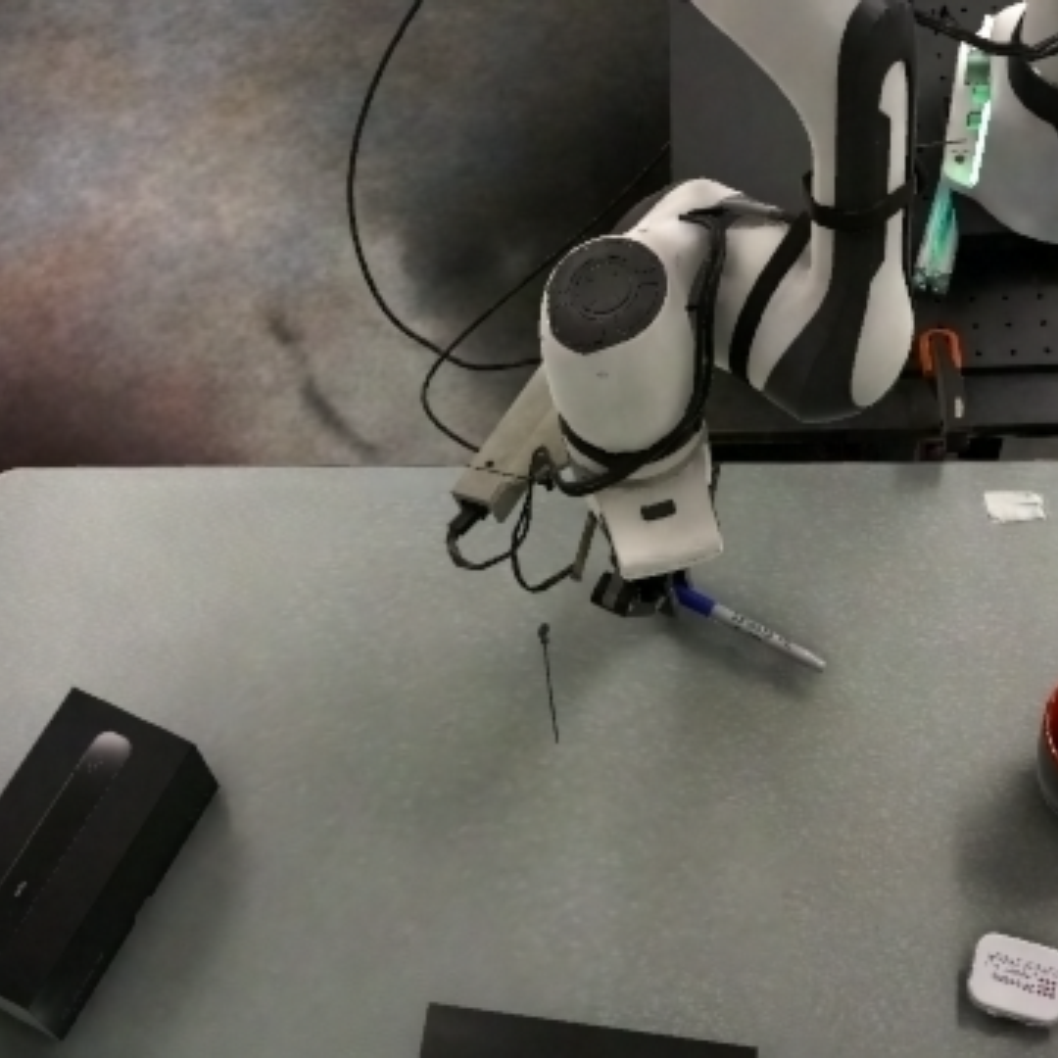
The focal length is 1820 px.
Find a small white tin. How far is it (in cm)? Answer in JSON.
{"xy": [1035, 977], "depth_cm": 114.5}
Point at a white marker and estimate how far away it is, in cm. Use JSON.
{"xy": [750, 627], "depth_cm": 127.5}
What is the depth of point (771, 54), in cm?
92.8
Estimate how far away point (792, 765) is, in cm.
125.0
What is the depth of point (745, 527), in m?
1.35
